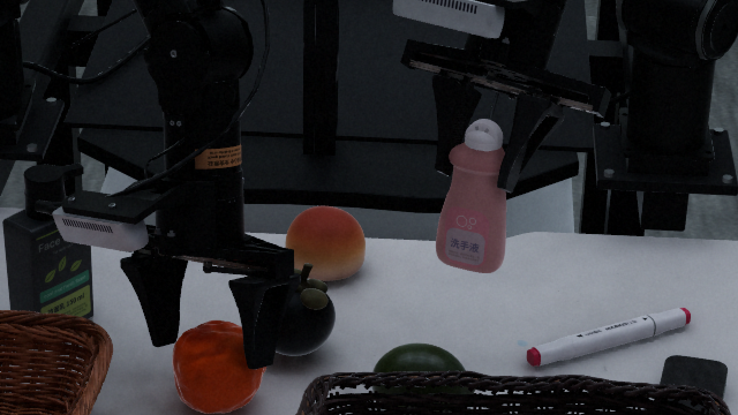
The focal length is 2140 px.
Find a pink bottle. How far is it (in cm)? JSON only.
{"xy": [474, 234], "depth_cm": 164.2}
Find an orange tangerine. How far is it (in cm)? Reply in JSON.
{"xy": [202, 364], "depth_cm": 159.6}
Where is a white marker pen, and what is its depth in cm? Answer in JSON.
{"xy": [618, 334], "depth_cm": 172.9}
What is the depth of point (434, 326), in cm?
175.3
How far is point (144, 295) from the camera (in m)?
1.642
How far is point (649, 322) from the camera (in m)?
1.743
